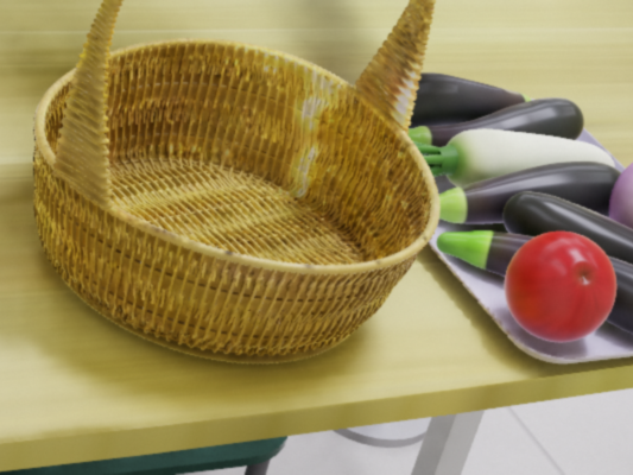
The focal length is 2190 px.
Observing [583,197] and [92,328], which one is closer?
[92,328]

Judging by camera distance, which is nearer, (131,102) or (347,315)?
(347,315)

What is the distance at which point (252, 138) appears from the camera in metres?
1.448

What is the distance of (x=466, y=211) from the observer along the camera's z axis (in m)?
1.472

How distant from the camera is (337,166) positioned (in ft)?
4.676

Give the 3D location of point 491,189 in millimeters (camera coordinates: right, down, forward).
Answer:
(118, -32, 1477)

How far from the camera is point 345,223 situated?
1418mm

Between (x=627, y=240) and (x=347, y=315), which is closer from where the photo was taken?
(x=347, y=315)

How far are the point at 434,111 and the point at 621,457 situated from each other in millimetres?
1174

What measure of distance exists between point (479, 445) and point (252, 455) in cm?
59.7

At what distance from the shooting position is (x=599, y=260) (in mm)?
1354

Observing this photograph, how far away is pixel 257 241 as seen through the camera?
1.385 meters

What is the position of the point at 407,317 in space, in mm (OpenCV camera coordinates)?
(57, 50, 1377)

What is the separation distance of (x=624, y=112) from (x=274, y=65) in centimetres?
38.1

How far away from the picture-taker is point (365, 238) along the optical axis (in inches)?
55.06

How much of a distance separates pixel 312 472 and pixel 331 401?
1185 millimetres

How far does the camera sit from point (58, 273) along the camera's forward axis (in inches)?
51.36
